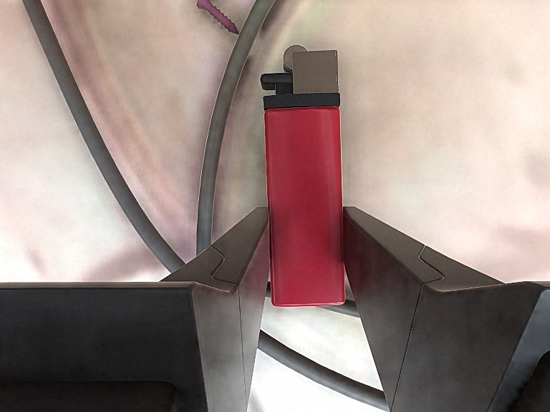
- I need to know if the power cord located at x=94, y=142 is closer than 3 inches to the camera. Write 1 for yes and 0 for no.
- 0
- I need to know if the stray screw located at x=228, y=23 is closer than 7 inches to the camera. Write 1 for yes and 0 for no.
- 1
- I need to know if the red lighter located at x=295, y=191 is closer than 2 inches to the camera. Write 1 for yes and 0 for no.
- 0
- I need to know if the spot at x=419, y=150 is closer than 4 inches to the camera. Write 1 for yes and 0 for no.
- 0
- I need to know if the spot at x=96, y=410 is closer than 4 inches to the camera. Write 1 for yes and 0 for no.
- 1
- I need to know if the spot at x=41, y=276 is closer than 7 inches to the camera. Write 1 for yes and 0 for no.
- 1
